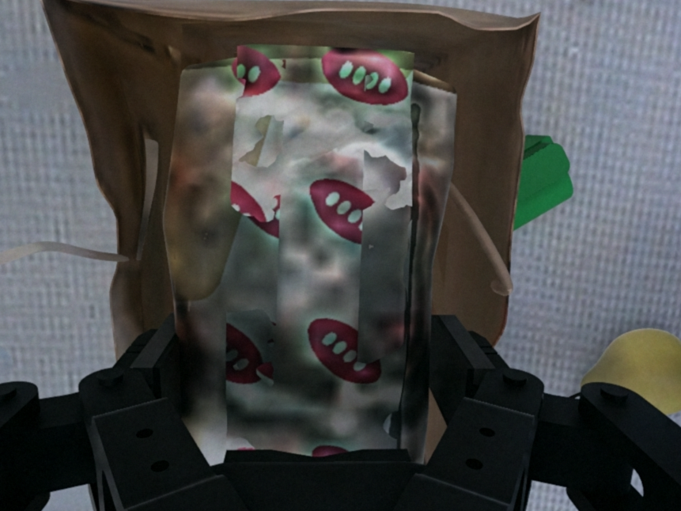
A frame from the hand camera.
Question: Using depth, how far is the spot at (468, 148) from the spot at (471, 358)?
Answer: Estimated: 174 mm.

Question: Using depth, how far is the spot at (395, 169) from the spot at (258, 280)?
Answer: Estimated: 43 mm.

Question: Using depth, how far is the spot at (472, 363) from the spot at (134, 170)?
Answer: Estimated: 141 mm.

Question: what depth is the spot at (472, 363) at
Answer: 119 mm from the camera.

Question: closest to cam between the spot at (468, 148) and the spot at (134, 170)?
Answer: The spot at (134, 170) sits closer.

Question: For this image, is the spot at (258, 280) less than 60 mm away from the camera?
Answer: No.

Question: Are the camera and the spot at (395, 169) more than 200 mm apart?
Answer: No.

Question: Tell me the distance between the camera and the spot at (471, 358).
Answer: It's 122 mm away.

